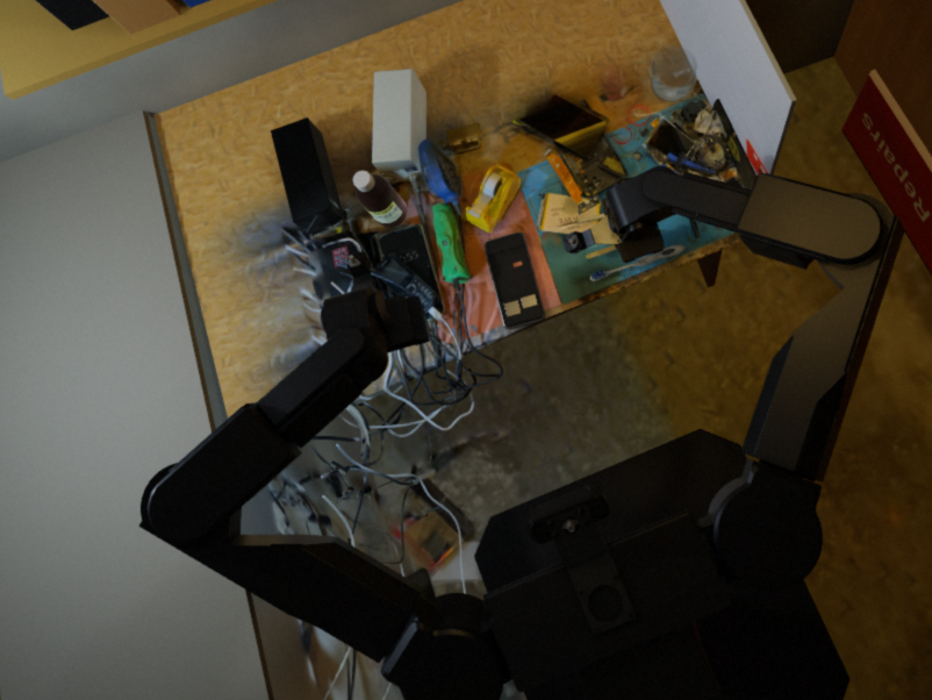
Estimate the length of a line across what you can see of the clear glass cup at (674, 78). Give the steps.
Actual size ~ 8.7 cm
Edges: (674, 46), (674, 100)
Size in the image = 100 - 46 = 54 px
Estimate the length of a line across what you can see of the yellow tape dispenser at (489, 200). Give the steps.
Actual size ~ 10.6 cm
Edges: (475, 225), (508, 169)
Size in the image = sqrt((508 - 475)**2 + (225 - 169)**2) = 65 px
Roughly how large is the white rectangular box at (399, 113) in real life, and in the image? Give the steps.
Actual size ~ 18.5 cm
Edges: (398, 182), (400, 69)
Size in the image = sqrt((400 - 398)**2 + (182 - 69)**2) = 113 px
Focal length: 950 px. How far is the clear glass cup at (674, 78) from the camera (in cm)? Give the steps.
Distance = focal length * actual size / size in the image = 950 * 8.7 / 54 = 153.1 cm
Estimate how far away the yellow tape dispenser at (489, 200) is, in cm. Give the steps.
Distance = focal length * actual size / size in the image = 950 * 10.6 / 65 = 154.9 cm
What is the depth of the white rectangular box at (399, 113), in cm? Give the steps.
Distance = focal length * actual size / size in the image = 950 * 18.5 / 113 = 155.5 cm
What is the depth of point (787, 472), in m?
1.11
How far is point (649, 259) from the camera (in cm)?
150.6
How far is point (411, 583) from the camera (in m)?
1.16
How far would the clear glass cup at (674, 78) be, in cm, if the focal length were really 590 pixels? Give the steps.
Distance = focal length * actual size / size in the image = 590 * 8.7 / 54 = 95.1 cm
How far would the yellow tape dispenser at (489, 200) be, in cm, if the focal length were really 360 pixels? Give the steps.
Distance = focal length * actual size / size in the image = 360 * 10.6 / 65 = 58.7 cm
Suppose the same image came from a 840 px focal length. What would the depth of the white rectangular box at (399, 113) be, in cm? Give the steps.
Distance = focal length * actual size / size in the image = 840 * 18.5 / 113 = 137.5 cm
